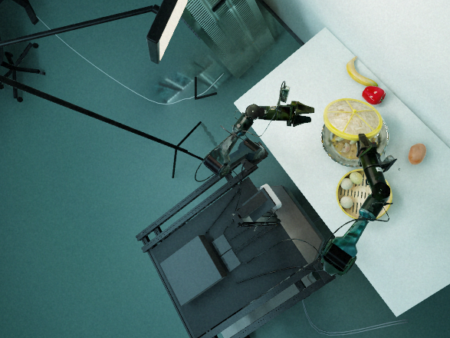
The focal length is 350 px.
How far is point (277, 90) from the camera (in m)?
1.806
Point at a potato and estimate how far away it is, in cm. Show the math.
Pixel: (420, 150)
Opposite edges: (411, 163), (421, 143)
Apparent size = sqrt((421 - 411)^2 + (163 - 143)^2) = 22 px
Real size: about 9.2 cm
Distance from the camera = focal length * real size / apparent size = 350 * 9.2 / 22 = 146.4 cm
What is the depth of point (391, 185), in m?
1.519
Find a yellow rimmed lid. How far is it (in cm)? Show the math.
Pixel: (343, 122)
Opposite edges: (323, 119), (382, 119)
Apparent size = 382 - 323 = 59 px
Real size: about 22.3 cm
Distance from the camera = focal length * real size / apparent size = 350 * 22.3 / 59 = 132.3 cm
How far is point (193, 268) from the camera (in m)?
1.719
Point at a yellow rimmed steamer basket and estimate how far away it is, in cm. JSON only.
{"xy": [363, 190], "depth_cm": 153.2}
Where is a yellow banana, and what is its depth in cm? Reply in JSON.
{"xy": [362, 81], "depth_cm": 162.2}
